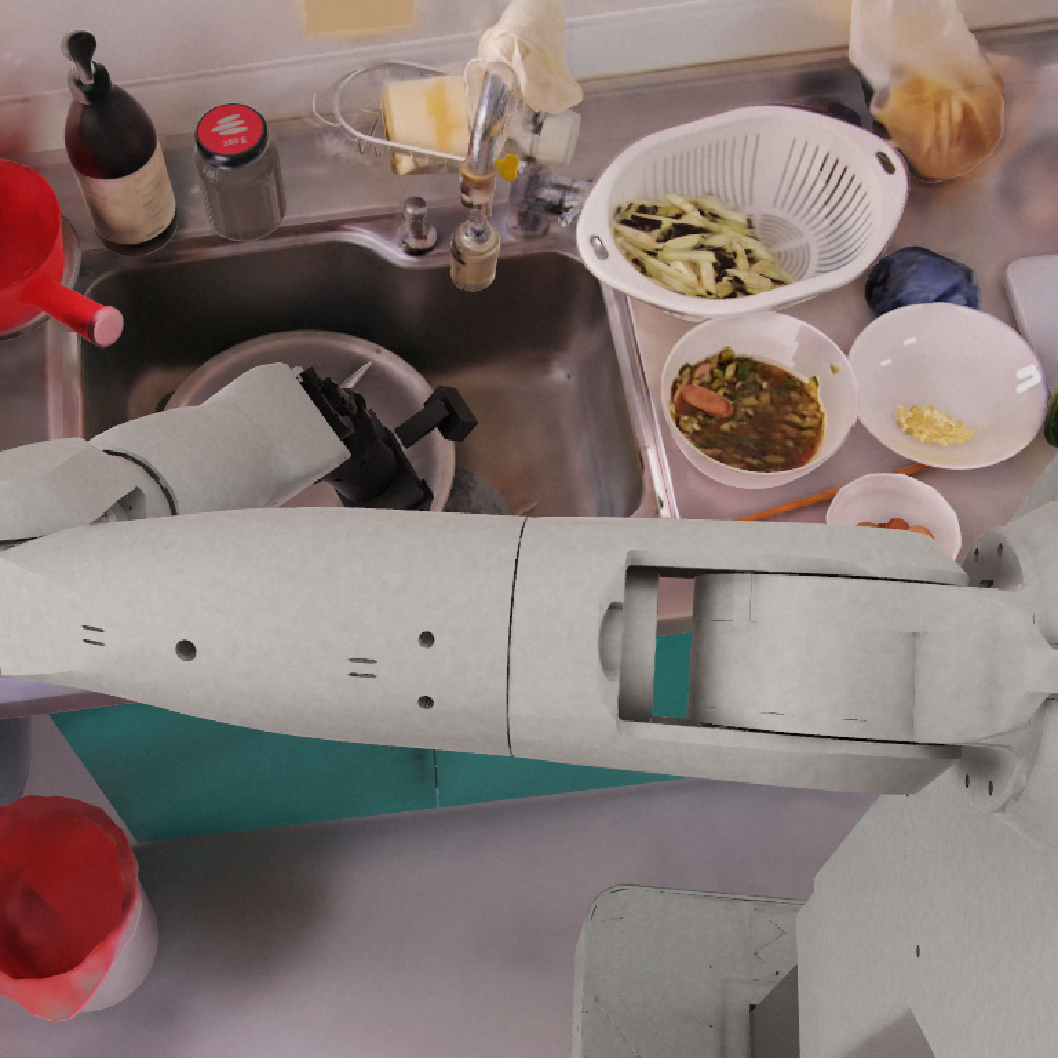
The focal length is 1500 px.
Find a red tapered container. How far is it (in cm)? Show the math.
Position in the image: (6, 897)
Opposite edges: (10, 803), (79, 1011)
Size in the image = √((79 - 10)² + (1011 - 803)²) = 219 px
True size ≈ 26.7 cm
Depth = focal length × true size / size in the image = 1500 × 26.7 / 219 = 182.9 cm
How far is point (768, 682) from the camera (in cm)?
63.8
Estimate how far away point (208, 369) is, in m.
1.661
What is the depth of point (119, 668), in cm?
71.6
